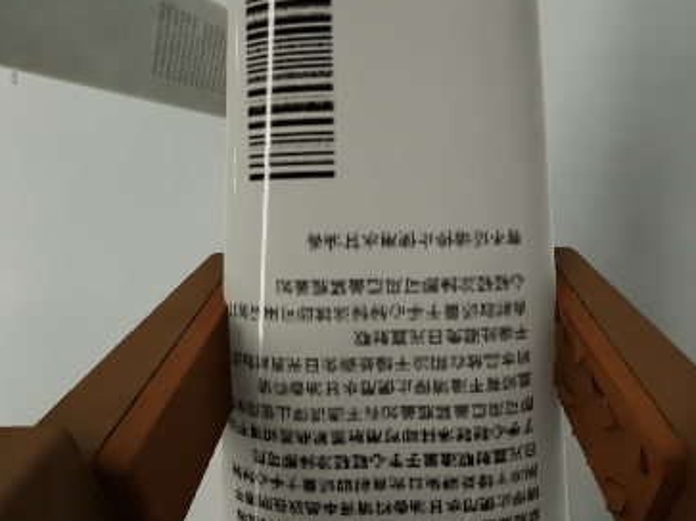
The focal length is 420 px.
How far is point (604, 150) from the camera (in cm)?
12.7
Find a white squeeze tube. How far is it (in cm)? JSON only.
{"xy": [361, 29], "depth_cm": 4.4}
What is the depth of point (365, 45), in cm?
4.4
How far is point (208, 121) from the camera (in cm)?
20.8
